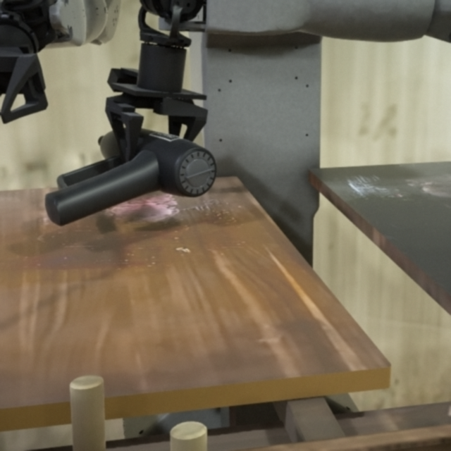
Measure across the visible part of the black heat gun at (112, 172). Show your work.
Actual size ≈ 18.4 cm
Opposite edges: (57, 185), (209, 151)
Size in the image = √((209 - 57)² + (185 - 151)²) = 156 px
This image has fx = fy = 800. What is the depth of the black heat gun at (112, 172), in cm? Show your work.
Depth = focal length × actual size / size in the image = 800 × 18.4 / 156 = 94.4 cm
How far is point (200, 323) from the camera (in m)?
0.714
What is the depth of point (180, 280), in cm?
81.6
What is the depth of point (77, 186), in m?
0.891
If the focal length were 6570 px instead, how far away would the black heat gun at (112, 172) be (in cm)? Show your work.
Depth = focal length × actual size / size in the image = 6570 × 18.4 / 156 = 774.9 cm
